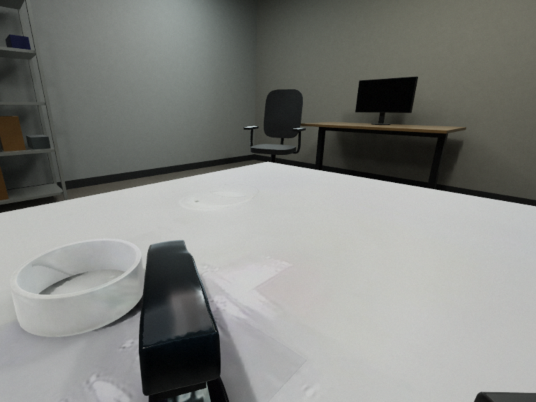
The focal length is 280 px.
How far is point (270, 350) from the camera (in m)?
0.193
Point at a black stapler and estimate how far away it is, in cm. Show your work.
Position in the image: (167, 323)
Edges: (138, 330), (214, 319)
Span in the image = √((214 - 138)² + (330 - 319)²) = 77 px
Real span ≈ 3.5 cm
Depth = focal length · real span / span in the image = 280 · 3.5 / 77 = 12.7 cm
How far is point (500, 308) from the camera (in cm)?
23.4
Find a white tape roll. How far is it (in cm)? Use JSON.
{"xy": [77, 308], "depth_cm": 20.1}
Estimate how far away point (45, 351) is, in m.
0.192
